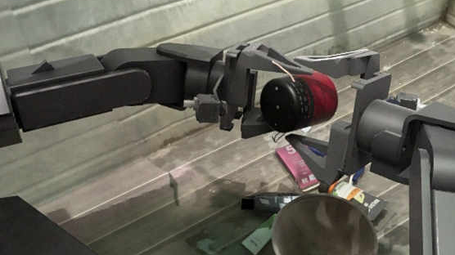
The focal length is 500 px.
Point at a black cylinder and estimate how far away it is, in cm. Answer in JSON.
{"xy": [280, 99], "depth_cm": 56.9}
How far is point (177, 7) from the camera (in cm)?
80.1
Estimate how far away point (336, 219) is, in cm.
72.8
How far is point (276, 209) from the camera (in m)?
0.852
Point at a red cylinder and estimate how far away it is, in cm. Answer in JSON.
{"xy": [327, 97], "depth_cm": 58.6}
